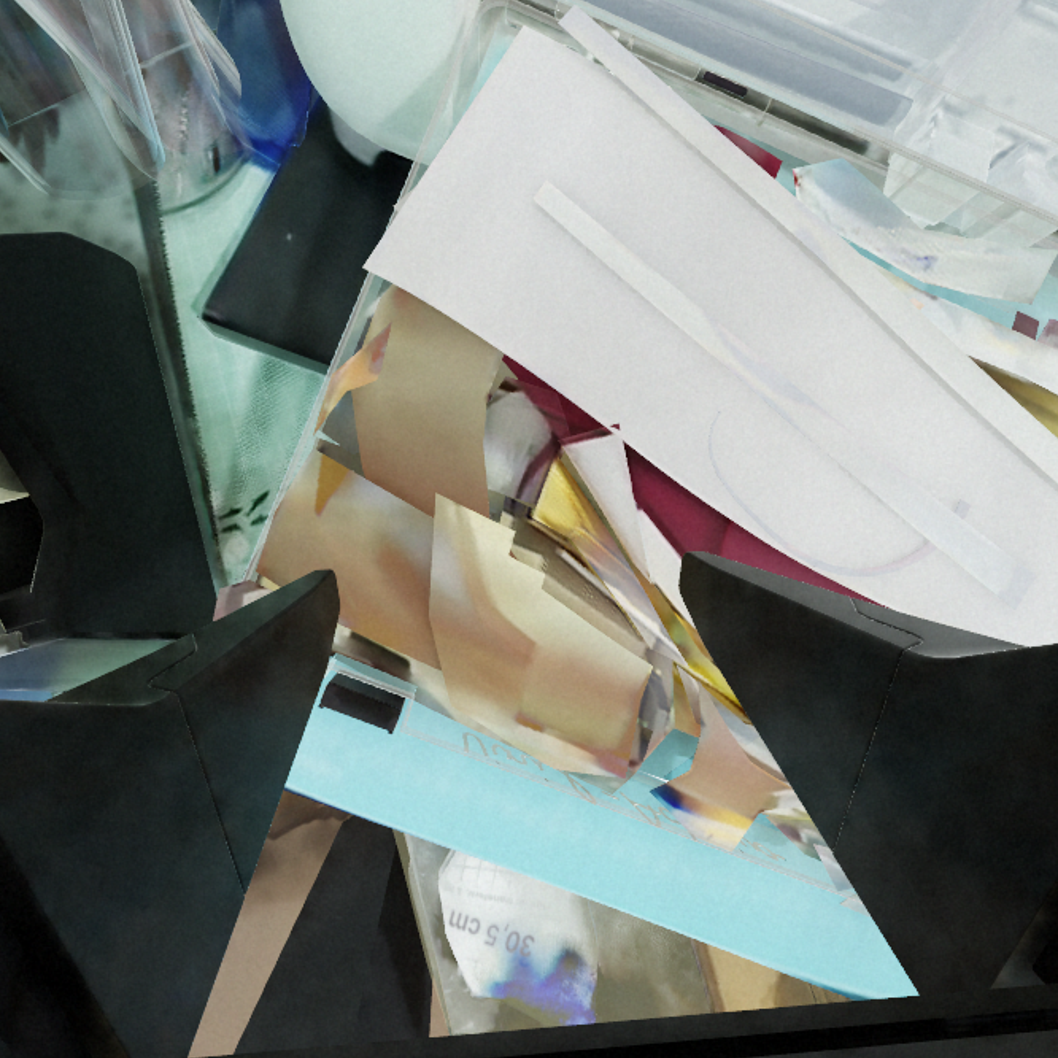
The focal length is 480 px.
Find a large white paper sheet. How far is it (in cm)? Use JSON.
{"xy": [496, 247], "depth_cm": 16.6}
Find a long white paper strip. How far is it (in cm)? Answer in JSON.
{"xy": [1039, 445], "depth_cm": 17.3}
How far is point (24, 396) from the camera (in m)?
0.17
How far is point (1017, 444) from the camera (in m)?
0.17
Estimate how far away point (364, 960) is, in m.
0.51
